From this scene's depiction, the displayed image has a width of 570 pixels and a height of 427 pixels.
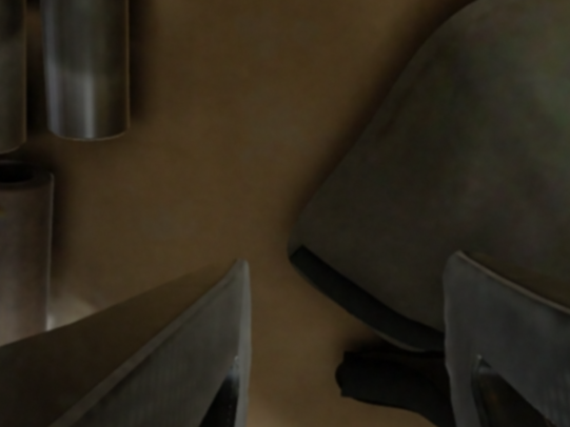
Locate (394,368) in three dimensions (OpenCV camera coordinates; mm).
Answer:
(30, 42, 145)

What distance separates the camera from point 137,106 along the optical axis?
0.127m

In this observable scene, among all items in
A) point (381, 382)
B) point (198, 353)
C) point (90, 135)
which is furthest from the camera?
point (381, 382)

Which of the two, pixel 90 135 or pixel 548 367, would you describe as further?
pixel 90 135

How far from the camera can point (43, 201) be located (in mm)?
126

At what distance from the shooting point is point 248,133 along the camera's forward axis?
0.421 ft

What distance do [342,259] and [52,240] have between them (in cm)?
7.8

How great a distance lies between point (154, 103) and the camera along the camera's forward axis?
0.126 metres

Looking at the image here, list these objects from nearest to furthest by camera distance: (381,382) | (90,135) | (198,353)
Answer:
1. (198,353)
2. (90,135)
3. (381,382)

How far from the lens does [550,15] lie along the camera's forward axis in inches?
4.03

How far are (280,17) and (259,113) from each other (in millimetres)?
23

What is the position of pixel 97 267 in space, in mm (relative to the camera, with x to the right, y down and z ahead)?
(-51, 14, 146)

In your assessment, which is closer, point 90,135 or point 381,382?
point 90,135

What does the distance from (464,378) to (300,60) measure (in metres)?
0.081

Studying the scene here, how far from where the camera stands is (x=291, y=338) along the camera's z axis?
0.153m

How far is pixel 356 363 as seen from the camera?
0.145m

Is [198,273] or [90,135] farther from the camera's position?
[90,135]

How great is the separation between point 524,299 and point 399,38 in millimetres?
86

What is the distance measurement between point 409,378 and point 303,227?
0.052 metres

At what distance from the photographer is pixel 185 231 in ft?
0.460

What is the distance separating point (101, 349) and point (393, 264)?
0.326 ft

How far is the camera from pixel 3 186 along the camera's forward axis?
0.119 metres

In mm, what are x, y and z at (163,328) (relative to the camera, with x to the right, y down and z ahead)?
(-8, 8, 38)
